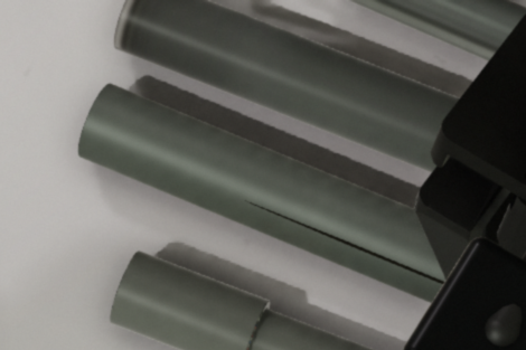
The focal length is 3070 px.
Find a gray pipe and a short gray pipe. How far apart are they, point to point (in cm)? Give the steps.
Gray pipe: pixel (285, 77), depth ≈ 104.5 cm
Short gray pipe: pixel (271, 340), depth ≈ 103.1 cm
Difference across the image ≈ 9.0 cm
Depth difference = 104.5 − 103.1 = 1.4 cm
Straight-line distance = √(difference across the image² + depth difference²) = √(9.0² + 1.4²) = 9.1 cm
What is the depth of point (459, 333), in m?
0.846
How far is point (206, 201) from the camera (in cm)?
104.5
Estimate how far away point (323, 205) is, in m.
1.036
